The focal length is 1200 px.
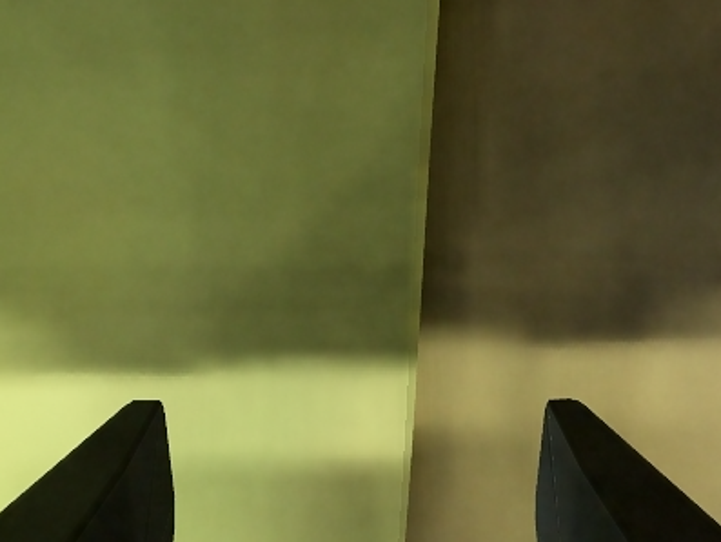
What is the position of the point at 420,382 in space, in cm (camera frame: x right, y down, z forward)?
(0.7, 1.2, 13.2)

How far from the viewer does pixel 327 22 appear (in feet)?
0.285

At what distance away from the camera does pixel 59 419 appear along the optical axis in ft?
0.428

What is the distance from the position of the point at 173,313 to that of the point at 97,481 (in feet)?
0.100

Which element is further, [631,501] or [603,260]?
[603,260]

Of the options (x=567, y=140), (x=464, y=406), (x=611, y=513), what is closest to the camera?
(x=611, y=513)

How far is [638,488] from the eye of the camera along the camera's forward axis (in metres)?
0.085

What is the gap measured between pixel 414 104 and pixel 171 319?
0.036 metres

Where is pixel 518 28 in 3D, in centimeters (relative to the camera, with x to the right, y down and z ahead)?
(1.2, -1.9, 9.2)

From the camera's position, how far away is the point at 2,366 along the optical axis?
12.2 cm

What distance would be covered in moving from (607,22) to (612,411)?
0.058 meters

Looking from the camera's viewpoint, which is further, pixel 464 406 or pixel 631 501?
pixel 464 406

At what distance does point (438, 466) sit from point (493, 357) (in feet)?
0.080

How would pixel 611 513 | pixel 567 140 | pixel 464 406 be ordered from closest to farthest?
pixel 611 513 → pixel 567 140 → pixel 464 406

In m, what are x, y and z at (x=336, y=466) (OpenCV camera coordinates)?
(-0.003, 0.023, 0.139)

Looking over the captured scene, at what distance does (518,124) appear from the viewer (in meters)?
0.100

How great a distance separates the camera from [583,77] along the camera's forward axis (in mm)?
96

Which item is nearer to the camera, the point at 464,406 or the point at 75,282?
the point at 75,282

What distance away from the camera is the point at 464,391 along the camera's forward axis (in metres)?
0.133

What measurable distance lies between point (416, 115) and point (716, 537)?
39 millimetres

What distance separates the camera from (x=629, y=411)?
137 millimetres

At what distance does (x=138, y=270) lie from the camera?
0.110 m
